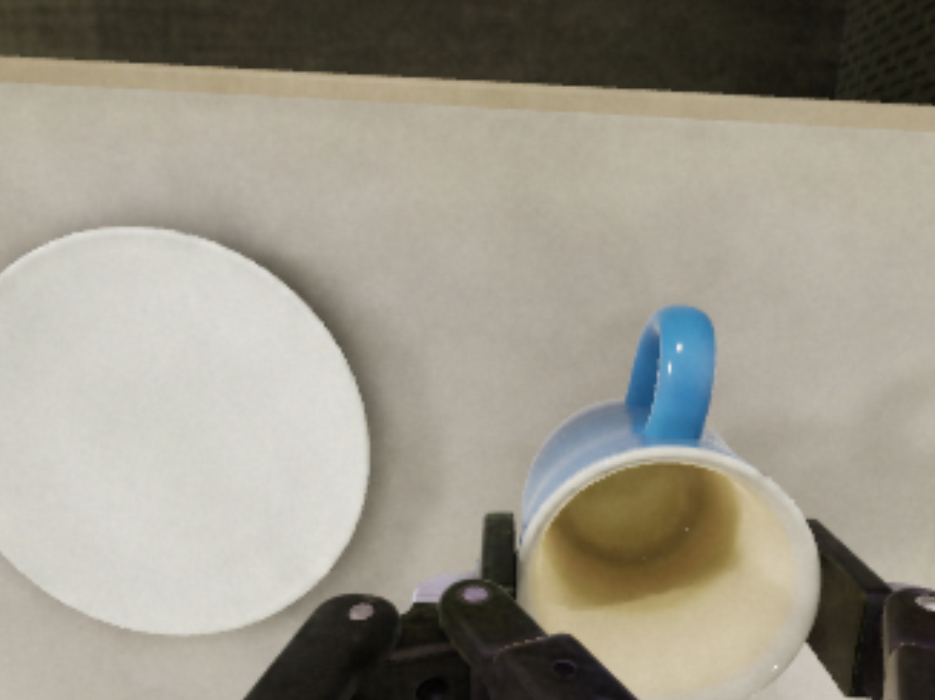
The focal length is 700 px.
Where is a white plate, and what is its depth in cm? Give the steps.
Location: (196, 385)
Endpoints: (0, 275), (312, 587)
Size in the image = sqrt((312 - 0)^2 + (587 - 275)^2) = 441 px
Real size ≈ 14.0 cm
Depth = focal length * real size / size in the image = 700 * 14.0 / 441 = 22.2 cm
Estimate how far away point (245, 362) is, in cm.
23.3
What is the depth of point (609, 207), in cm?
22.5
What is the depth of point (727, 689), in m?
0.15
